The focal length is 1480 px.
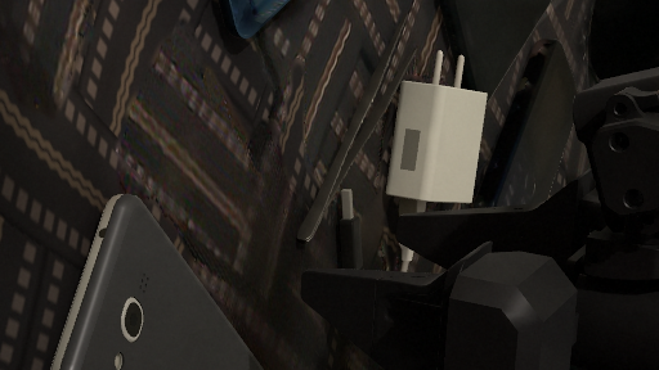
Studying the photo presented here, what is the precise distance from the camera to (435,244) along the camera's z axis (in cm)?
58.0

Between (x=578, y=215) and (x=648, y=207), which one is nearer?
(x=648, y=207)

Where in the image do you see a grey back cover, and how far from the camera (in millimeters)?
[152, 262], 483 millimeters

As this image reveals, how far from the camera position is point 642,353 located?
0.480 m

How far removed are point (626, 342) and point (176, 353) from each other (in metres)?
0.148

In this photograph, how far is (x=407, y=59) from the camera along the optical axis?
69.6 cm

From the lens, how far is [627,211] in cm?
45.7

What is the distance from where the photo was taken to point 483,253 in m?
0.468

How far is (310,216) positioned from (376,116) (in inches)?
2.77

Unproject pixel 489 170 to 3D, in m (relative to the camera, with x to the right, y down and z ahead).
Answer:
(0.084, -0.008, 0.775)

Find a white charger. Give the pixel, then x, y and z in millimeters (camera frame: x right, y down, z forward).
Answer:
(430, 135), at (46, -23, 682)

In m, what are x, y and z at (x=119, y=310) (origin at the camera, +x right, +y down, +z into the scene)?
(-0.066, 0.039, 0.462)

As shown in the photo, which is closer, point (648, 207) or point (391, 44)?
point (648, 207)

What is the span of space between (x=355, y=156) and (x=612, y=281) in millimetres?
189

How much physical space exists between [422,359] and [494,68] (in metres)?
0.305

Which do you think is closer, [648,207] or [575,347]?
[648,207]

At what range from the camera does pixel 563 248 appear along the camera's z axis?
56.4 centimetres

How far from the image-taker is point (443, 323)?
456mm

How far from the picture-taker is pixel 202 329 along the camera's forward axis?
0.516 m
